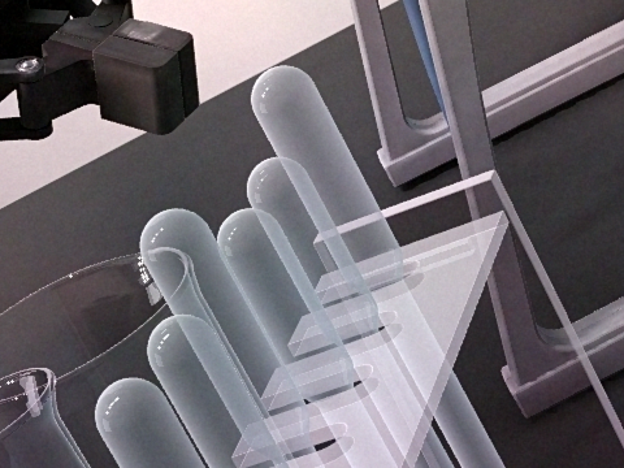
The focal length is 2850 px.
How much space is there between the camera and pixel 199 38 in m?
1.817

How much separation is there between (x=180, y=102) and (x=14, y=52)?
0.046m

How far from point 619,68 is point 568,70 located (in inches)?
0.86

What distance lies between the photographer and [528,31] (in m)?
1.352

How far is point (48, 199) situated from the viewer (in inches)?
58.64

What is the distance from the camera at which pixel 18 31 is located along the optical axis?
654mm

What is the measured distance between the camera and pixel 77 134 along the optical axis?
1.828 m

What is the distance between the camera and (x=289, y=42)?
1.824 m

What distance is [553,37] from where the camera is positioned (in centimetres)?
132.7

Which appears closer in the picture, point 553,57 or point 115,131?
point 553,57

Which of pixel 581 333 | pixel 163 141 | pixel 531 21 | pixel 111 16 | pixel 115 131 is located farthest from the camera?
pixel 115 131

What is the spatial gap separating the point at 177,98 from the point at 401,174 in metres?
0.599

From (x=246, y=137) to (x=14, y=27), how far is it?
76.7 cm

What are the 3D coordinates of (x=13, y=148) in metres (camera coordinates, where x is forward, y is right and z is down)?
(1.827, -0.191, -0.055)

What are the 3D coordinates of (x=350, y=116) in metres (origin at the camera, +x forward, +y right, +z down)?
(1.368, 0.018, -0.057)

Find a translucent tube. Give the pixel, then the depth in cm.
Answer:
[220, 399], 52.7 cm

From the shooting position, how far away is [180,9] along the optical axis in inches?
71.28

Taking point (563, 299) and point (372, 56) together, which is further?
point (372, 56)
